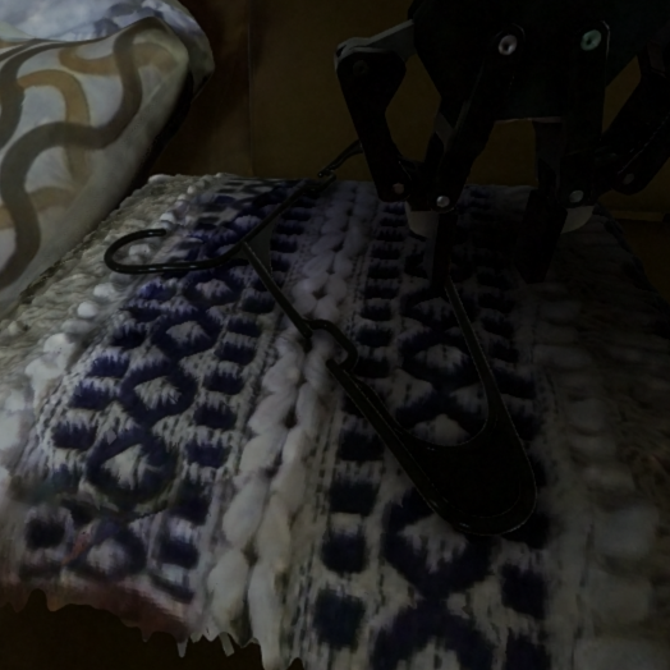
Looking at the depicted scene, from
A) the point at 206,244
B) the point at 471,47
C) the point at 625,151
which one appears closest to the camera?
the point at 471,47

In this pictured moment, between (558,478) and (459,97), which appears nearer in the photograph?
(459,97)

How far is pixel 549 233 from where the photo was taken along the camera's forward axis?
0.681ft

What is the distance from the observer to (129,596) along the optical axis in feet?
0.69

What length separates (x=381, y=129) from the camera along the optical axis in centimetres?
17.4

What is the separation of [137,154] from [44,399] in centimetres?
35.6

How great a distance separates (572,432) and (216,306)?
19.7cm

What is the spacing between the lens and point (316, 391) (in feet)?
0.81

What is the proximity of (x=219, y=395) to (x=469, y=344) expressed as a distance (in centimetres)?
13.2

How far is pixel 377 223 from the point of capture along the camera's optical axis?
0.37m

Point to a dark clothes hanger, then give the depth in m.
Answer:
(457, 483), 0.204 m

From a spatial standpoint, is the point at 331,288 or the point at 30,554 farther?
the point at 331,288

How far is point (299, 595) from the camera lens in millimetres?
203

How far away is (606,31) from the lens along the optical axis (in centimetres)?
15.5

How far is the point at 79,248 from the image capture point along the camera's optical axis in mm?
381

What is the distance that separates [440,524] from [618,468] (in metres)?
0.08

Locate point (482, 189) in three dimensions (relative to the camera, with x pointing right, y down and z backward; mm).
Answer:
(121, -127, -420)

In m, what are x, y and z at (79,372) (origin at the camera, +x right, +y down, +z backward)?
(-0.142, 0.020, -0.253)
